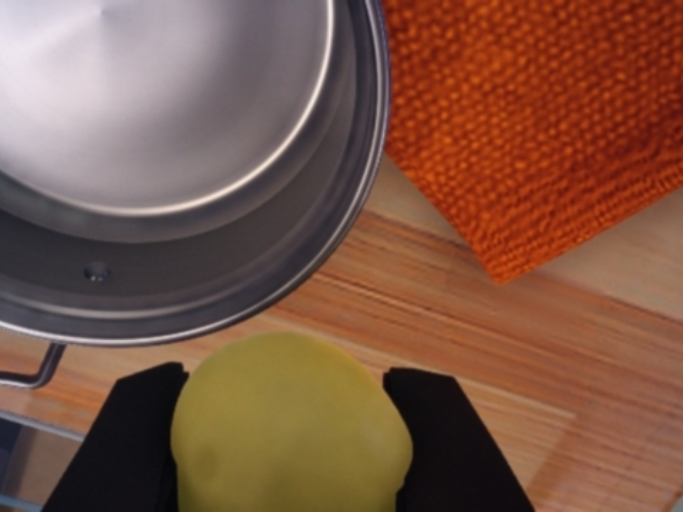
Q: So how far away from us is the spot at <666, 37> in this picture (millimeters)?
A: The spot at <666, 37> sits about 162 mm away.
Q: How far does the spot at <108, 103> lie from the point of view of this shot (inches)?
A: About 6.6 in.
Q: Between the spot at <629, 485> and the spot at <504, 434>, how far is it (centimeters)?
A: That's roughly 3.4 cm.
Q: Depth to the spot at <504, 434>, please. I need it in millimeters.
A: I'd say 216 mm.
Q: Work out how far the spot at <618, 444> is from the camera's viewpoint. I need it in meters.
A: Roughly 0.218 m.
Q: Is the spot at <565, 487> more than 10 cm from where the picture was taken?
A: yes
